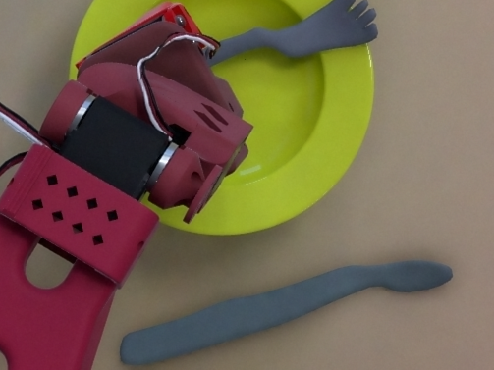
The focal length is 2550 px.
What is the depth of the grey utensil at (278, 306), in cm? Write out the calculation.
Actual size ≈ 14.5 cm
Opposite edges: (119, 349), (440, 263)
Apparent size = √((440 - 119)² + (349 - 263)²) = 332 px
Depth = focal length · actual size / apparent size = 2550 · 14.5 / 332 = 111.4 cm
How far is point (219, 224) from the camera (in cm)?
106.0
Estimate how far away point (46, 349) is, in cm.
89.2
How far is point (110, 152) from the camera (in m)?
0.899
